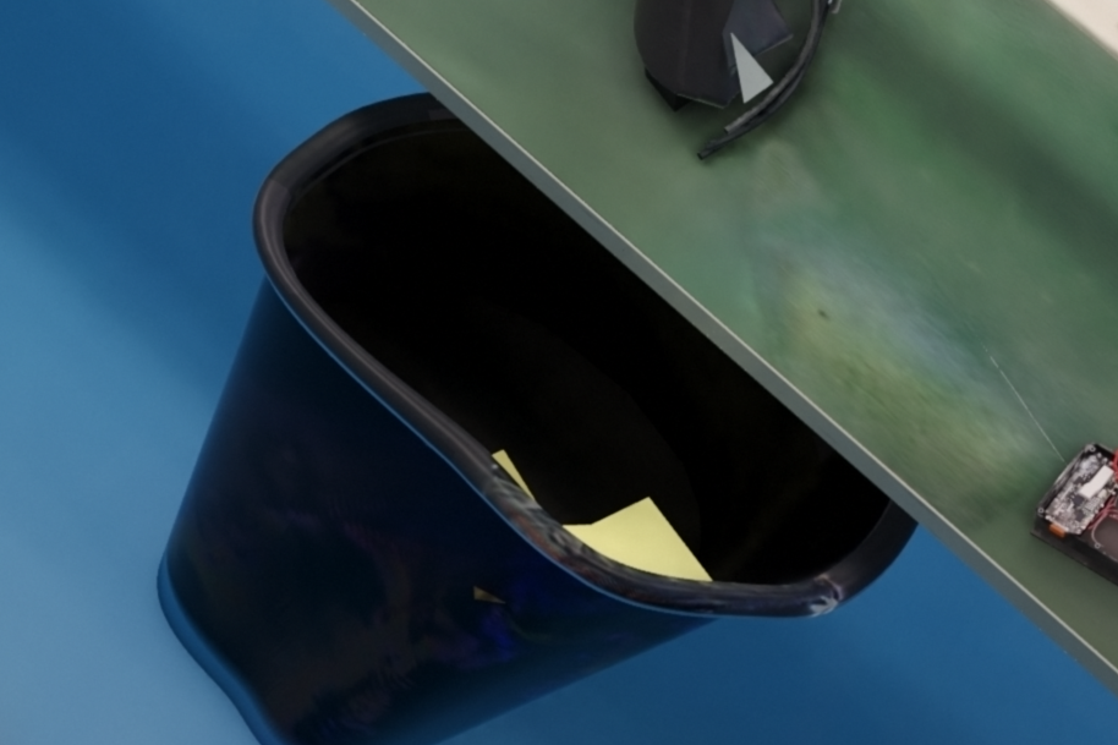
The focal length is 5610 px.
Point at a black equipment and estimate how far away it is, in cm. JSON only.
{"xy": [699, 18], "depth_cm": 436.2}
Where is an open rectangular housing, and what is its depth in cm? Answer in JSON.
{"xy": [1114, 505], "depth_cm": 421.0}
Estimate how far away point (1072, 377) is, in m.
4.289
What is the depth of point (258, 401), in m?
4.720
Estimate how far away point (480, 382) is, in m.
4.841
